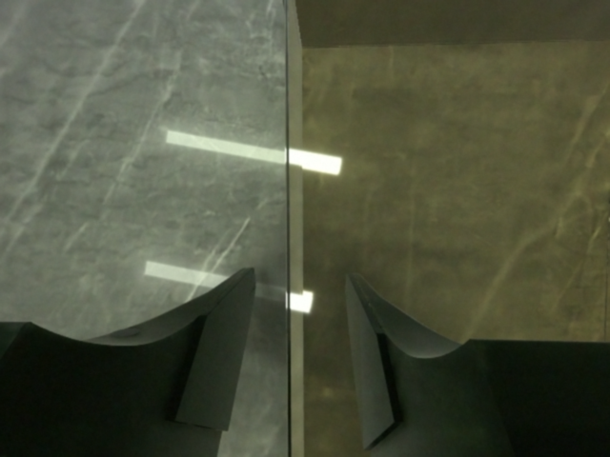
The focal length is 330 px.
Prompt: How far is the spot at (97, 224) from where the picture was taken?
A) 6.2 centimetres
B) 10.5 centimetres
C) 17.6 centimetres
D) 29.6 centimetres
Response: C)

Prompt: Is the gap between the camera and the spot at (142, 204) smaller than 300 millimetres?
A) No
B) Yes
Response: B)

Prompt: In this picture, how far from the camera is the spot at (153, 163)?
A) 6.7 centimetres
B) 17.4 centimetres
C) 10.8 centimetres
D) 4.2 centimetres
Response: B)

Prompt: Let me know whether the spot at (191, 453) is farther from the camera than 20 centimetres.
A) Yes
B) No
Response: B)

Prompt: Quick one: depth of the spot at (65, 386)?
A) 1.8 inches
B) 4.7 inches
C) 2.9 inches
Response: A)

